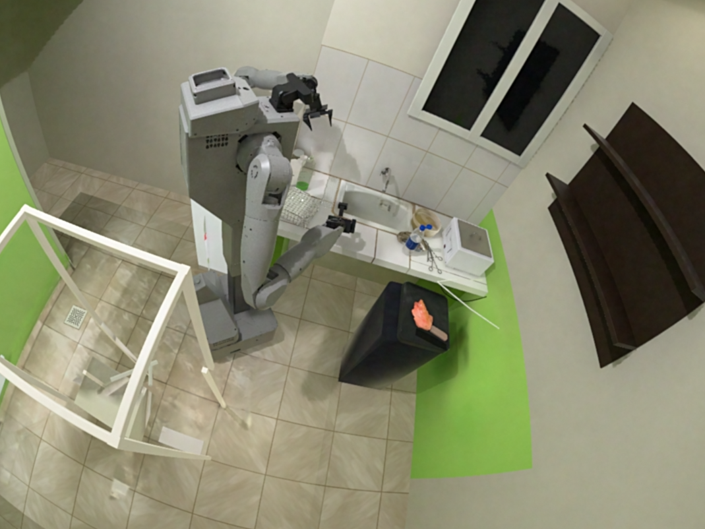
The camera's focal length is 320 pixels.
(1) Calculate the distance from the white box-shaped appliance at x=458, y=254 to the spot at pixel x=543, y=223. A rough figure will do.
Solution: About 0.5m
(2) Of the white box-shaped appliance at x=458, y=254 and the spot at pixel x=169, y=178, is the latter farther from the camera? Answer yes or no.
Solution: Yes
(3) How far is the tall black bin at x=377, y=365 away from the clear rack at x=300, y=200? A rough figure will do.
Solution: About 1.0m
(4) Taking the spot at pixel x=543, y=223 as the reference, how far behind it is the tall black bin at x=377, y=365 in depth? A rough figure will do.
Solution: About 0.4m
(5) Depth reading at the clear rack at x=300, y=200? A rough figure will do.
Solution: About 1.6m
